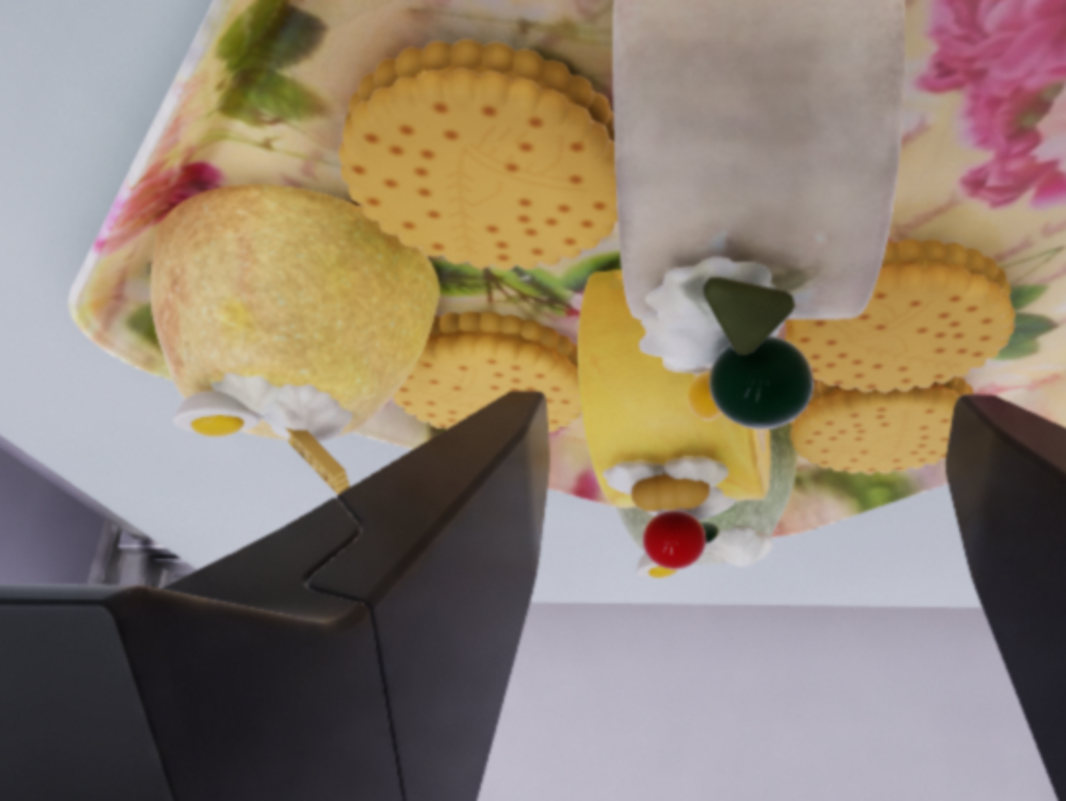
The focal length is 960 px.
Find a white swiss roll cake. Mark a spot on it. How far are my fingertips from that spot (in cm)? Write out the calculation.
Where the fingertips would meet: at (748, 436), depth ≈ 11.3 cm
White swiss roll cake: at (731, 224), depth ≈ 12.0 cm
Ahead = object depth - fingertip depth = 12.0 - 11.3 = 0.7 cm
Right of the fingertips ≈ -0.1 cm
Down from the fingertips ≈ -2.6 cm
Distance = sqrt(ahead^2 + right^2 + down^2) = sqrt(0.7^2 + (-0.1)^2 + (-2.6)^2) = 2.7 cm
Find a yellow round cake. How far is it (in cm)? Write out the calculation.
Pixel: (301, 338)
Edge pixels: (229, 434), (330, 196)
Size in the image = sqrt((330 - 229)^2 + (434 - 196)^2) = 259 px
True size ≈ 4.8 cm
Depth = focal length * true size / size in the image = 960 * 4.8 / 259 = 17.8 cm
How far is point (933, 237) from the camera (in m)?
0.193
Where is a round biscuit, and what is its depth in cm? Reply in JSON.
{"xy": [466, 105], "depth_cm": 14.7}
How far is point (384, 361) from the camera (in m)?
0.189
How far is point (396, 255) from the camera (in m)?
0.189
